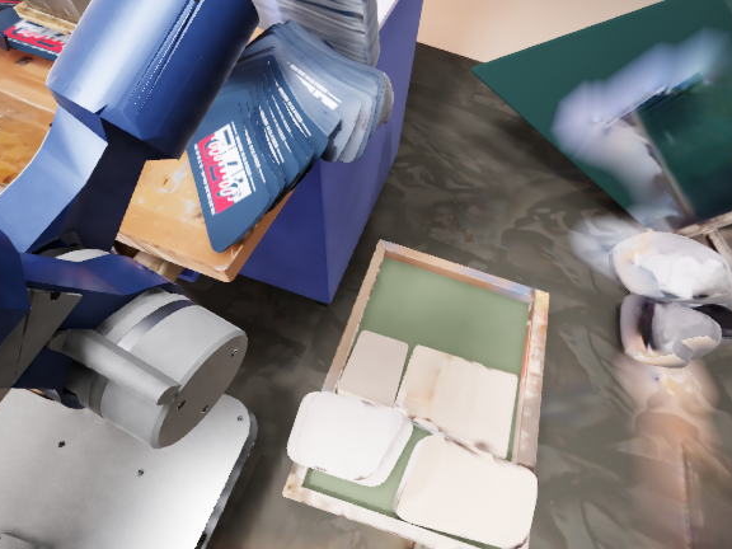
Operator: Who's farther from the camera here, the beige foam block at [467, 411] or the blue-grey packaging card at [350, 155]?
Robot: The beige foam block.
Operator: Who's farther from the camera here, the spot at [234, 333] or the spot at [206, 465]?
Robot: The spot at [206, 465].
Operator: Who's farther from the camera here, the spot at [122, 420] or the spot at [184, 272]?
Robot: The spot at [184, 272].
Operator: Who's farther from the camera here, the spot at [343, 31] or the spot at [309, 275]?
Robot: The spot at [309, 275].
